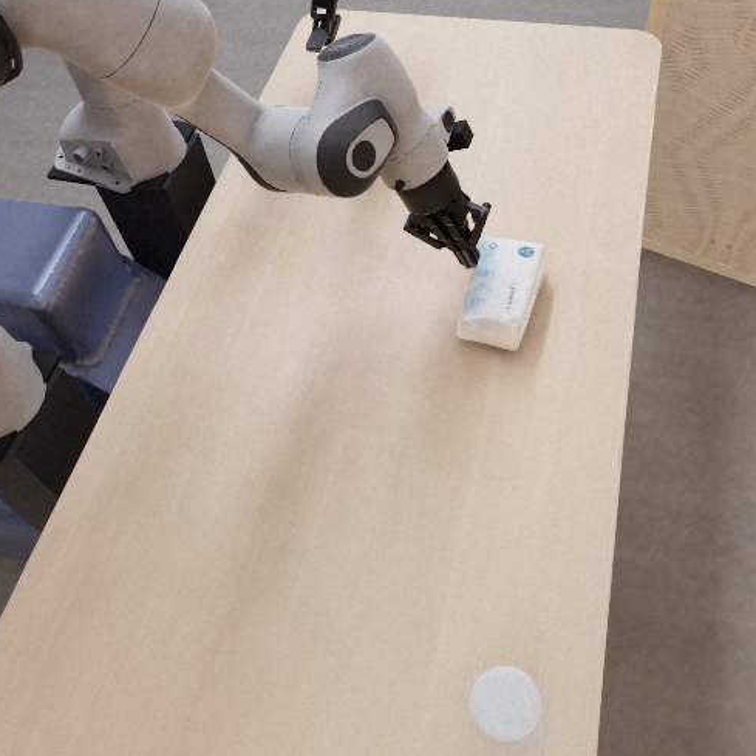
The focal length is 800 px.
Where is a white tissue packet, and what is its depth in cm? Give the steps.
Location: (497, 296)
Endpoints: (488, 344), (516, 241)
Size in the image = √((516 − 488)² + (344 − 241)²) = 107 px
Real size ≈ 15.2 cm
Distance from the camera = focal length × real size ÷ size in the image = 800 × 15.2 ÷ 107 = 113.6 cm
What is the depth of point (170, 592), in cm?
94.7
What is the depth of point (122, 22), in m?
0.650
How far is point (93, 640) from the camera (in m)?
0.921
